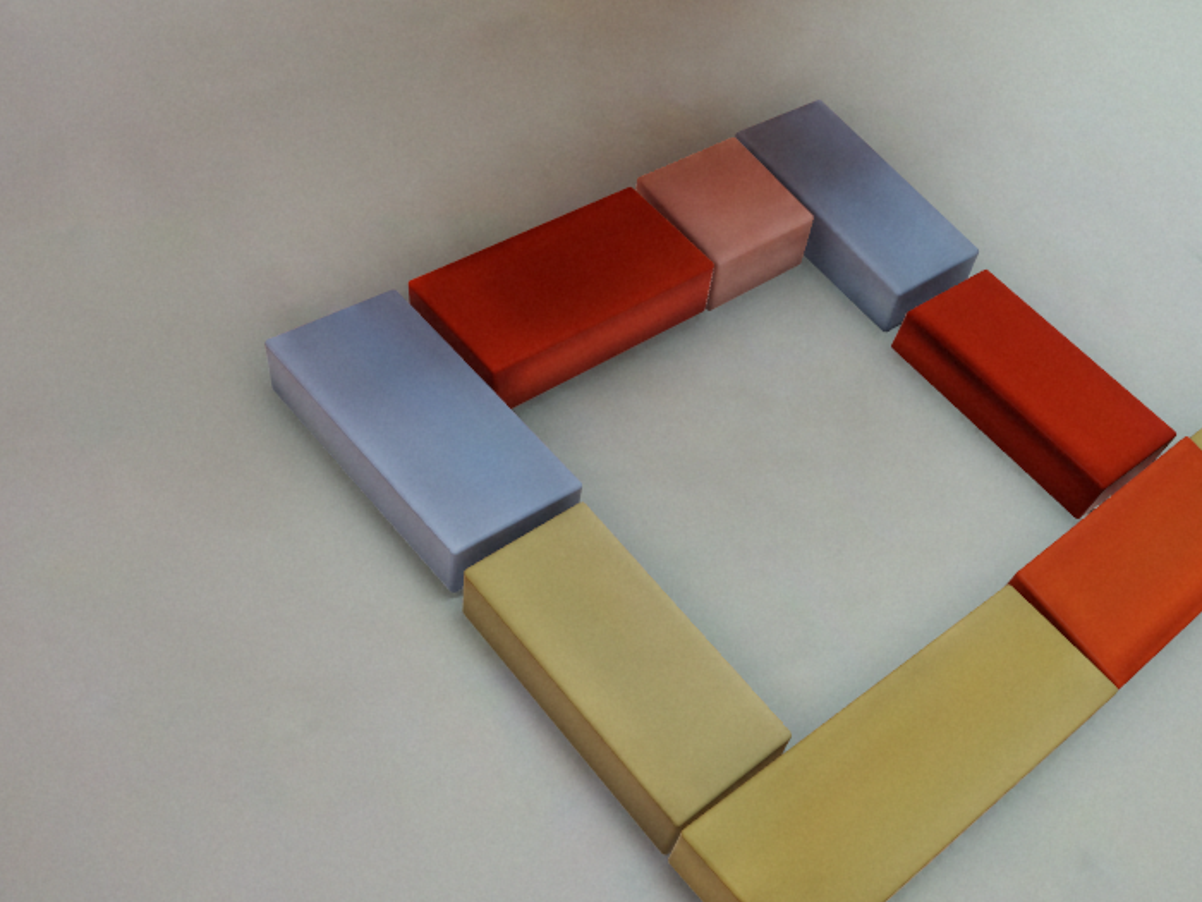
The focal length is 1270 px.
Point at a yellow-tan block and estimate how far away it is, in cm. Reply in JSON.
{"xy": [565, 591], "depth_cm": 21.9}
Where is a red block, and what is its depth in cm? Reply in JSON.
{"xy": [641, 265], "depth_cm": 26.2}
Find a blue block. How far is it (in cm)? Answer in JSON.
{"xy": [461, 442], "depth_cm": 23.0}
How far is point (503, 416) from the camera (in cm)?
23.5
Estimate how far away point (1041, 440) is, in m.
0.266
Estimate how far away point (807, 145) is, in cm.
29.8
